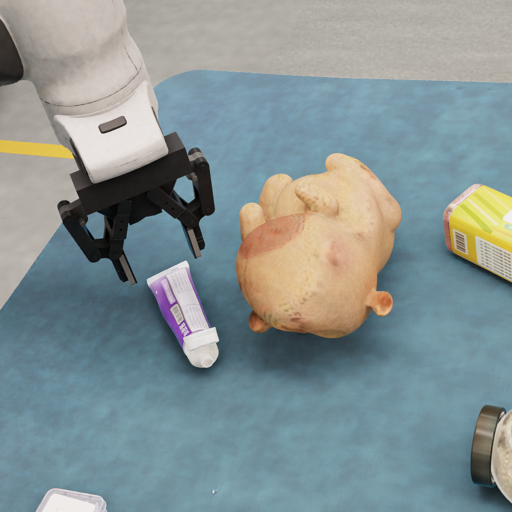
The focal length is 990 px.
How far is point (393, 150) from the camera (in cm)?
114.5
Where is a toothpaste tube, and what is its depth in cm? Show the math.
Position in the image: (171, 302)
Endpoints: (162, 315), (198, 297)
Size in pixels = √((198 − 162)² + (315 − 297)²) = 40 px
Real size ≈ 4.1 cm
Distance = focal length × real size ÷ size in pixels = 990 × 4.1 ÷ 40 = 101.5 cm
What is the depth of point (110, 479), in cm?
89.3
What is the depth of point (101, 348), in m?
1.02
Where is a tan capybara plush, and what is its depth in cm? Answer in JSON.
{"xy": [305, 250], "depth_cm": 84.2}
